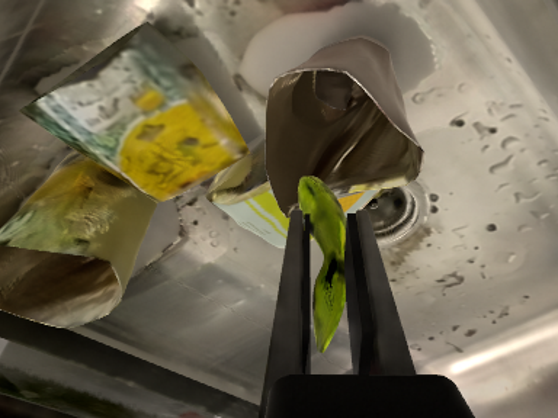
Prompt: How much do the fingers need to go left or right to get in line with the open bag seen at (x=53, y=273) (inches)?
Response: 6.9 in to the left or so.

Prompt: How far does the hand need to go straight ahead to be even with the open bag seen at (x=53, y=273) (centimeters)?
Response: 8.9 cm more.

